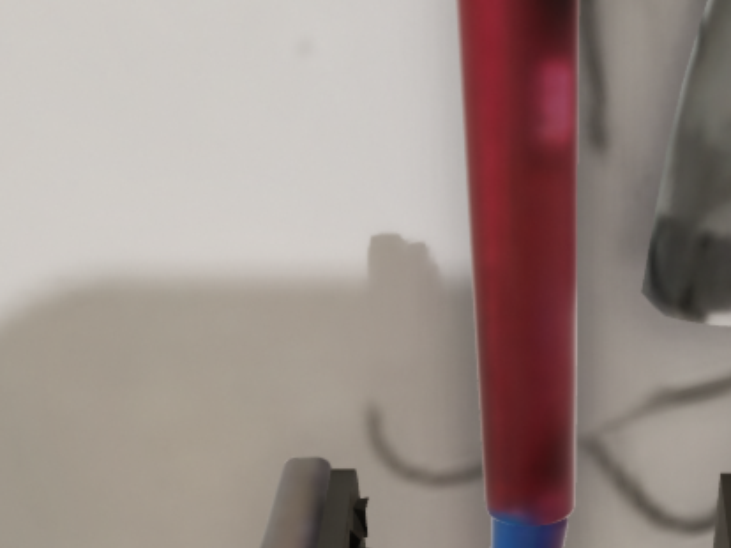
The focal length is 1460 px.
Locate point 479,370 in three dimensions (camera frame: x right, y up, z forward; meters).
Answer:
(0.012, -0.010, 0.154)

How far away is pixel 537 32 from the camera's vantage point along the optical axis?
14.1cm

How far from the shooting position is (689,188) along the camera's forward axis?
0.494ft

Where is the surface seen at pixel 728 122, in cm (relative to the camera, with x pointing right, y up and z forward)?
(3.7, 1.6, 14.9)

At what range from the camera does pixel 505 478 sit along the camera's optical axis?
0.505ft

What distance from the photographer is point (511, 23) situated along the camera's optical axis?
5.55 inches

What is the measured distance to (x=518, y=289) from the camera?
5.81 inches

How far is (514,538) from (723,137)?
0.158 feet

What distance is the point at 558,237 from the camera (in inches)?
5.79

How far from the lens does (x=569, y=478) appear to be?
15.5 cm

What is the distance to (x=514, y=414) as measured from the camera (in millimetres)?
151

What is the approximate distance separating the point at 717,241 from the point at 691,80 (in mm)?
17

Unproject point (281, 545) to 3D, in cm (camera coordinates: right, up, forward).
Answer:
(-0.7, -2.1, 11.5)

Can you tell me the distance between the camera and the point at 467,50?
5.70 inches
